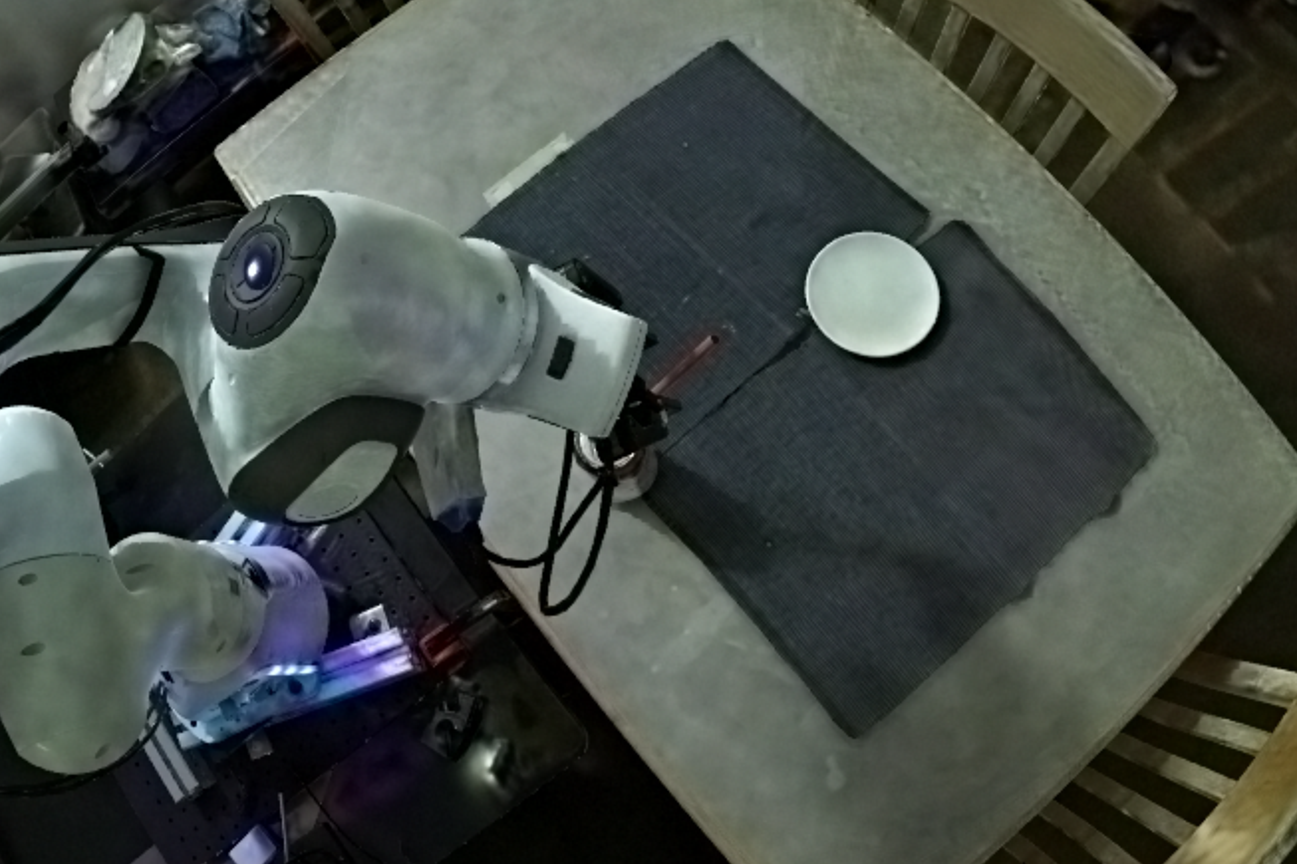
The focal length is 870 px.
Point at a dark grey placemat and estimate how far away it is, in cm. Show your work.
Location: (892, 491)
Endpoints: (798, 349), (1014, 599)
Apparent size = √((1014 − 798)² + (599 − 349)²) = 330 px
True size ≈ 32.7 cm
Depth = focal length × true size ÷ apparent size = 870 × 32.7 ÷ 330 = 86.2 cm
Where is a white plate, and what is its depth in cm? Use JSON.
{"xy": [894, 294], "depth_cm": 86.5}
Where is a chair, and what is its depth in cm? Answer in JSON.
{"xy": [1272, 809], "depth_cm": 60.6}
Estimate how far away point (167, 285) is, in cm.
40.2
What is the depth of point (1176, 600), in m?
0.768
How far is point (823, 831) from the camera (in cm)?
74.7
